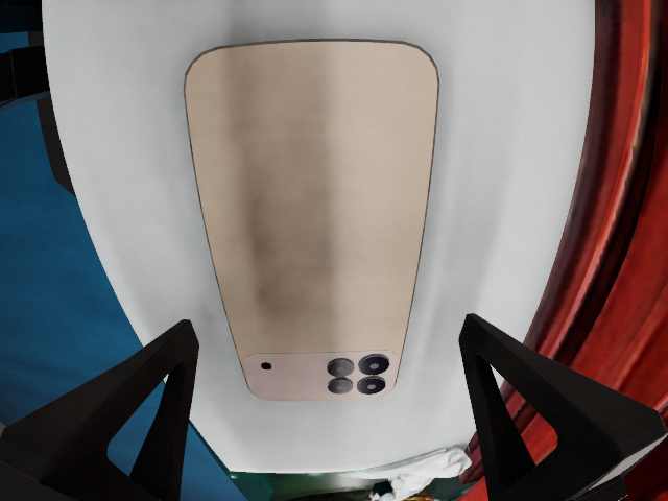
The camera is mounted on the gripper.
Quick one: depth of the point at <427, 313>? 14.8 centimeters.
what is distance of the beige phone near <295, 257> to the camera 11.9 centimeters.
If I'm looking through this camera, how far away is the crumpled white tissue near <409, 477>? 26.0 centimeters.
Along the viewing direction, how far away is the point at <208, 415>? 19.1 centimeters.
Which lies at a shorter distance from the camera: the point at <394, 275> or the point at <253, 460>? The point at <394, 275>.
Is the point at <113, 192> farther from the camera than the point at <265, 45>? Yes.
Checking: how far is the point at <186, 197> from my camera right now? 11.3 centimeters.
